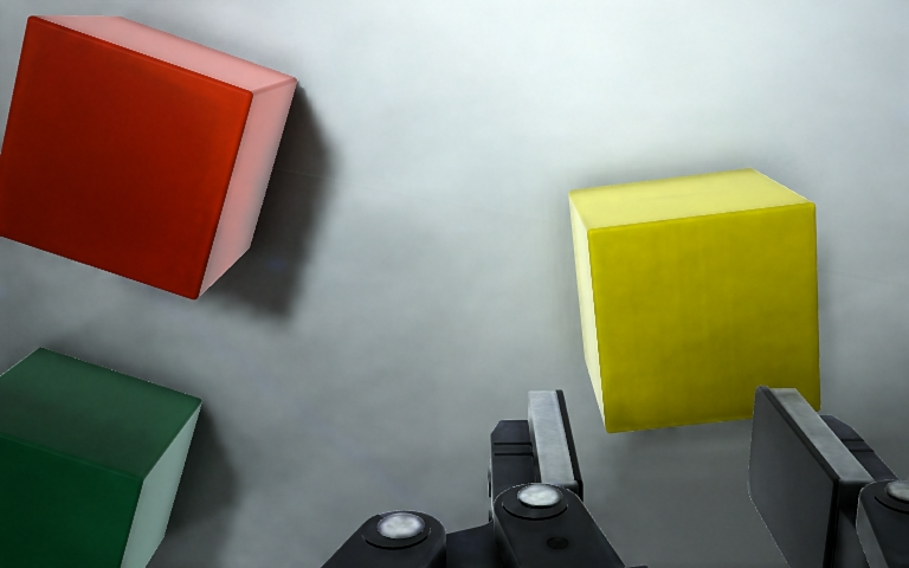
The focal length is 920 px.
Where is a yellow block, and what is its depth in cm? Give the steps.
Location: (689, 316)
Edges: (580, 311), (817, 286)
Apparent size = √((817 - 580)² + (311 - 286)²) = 238 px
Real size ≈ 5.5 cm
Depth = focal length × real size / apparent size = 920 × 5.5 / 238 = 21.3 cm
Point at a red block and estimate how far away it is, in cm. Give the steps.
Location: (162, 189)
Edges: (9, 109), (265, 193)
Apparent size = √((265 - 9)² + (193 - 109)²) = 269 px
Real size ≈ 6.3 cm
Depth = focal length × real size / apparent size = 920 × 6.3 / 269 = 21.5 cm
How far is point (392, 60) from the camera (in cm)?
24.0
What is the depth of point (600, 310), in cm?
20.5
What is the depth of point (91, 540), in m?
0.226
